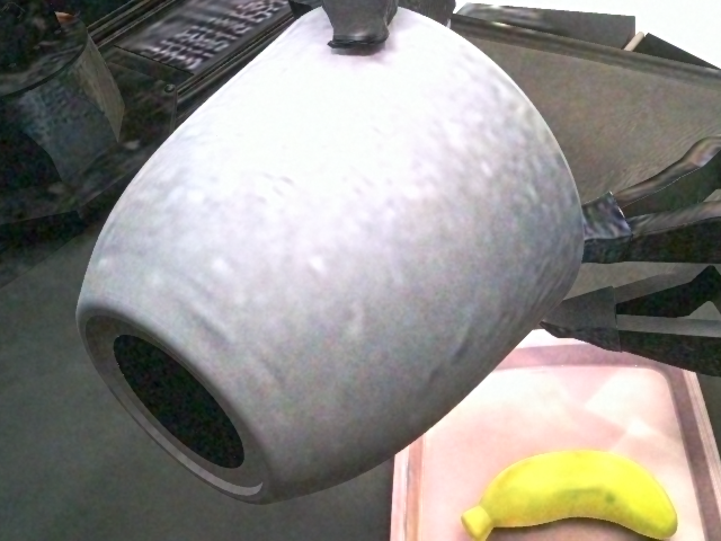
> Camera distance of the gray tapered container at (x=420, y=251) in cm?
about 24.8 centimetres
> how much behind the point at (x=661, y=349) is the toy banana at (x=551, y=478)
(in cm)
about 7.6 centimetres
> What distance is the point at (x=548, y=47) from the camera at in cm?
about 78.8 centimetres
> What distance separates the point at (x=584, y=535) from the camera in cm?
about 45.4 centimetres
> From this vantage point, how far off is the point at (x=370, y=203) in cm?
about 24.5 centimetres
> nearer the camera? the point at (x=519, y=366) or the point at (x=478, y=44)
the point at (x=519, y=366)
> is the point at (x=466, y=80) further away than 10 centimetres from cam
yes
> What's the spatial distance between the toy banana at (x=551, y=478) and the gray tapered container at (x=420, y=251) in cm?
about 23.0 centimetres
